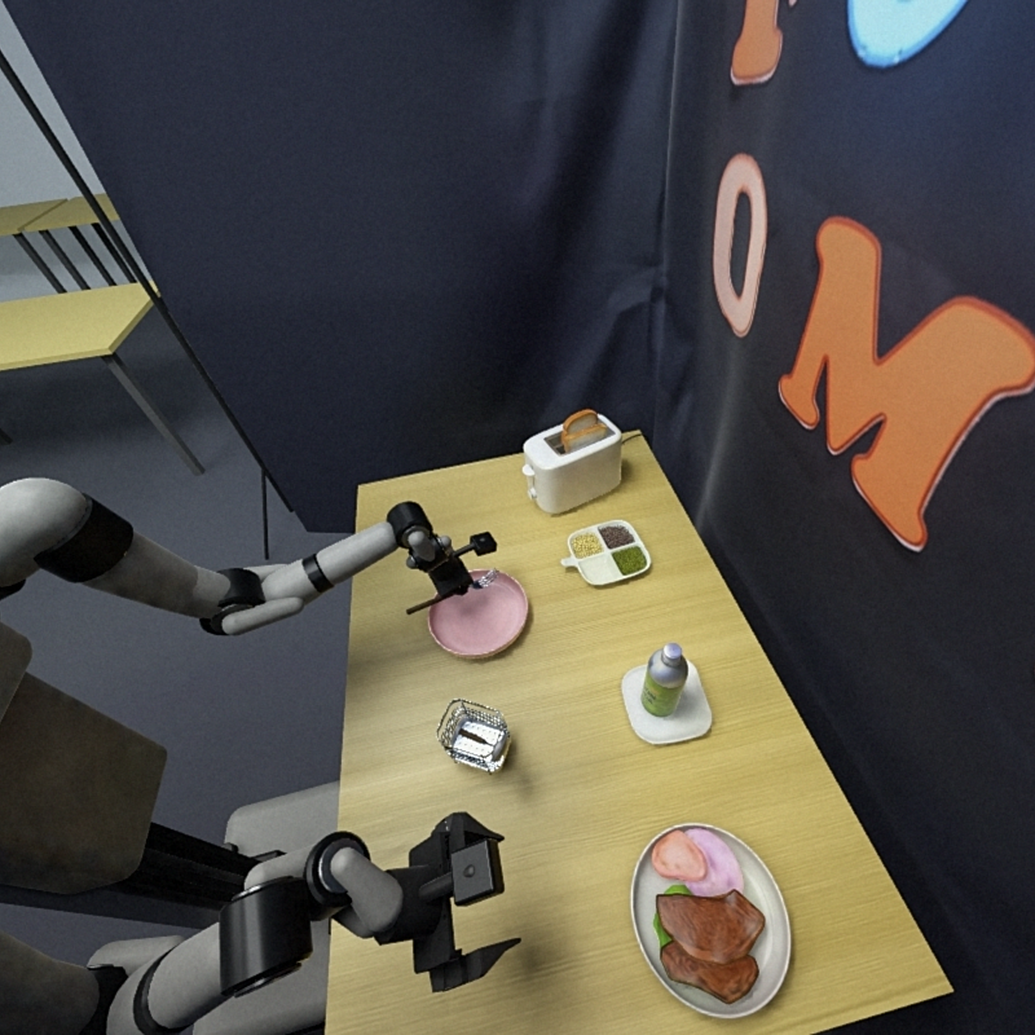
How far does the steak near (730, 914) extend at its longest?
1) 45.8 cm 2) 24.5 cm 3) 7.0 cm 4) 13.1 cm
4)

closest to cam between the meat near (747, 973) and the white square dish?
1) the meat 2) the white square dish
1)

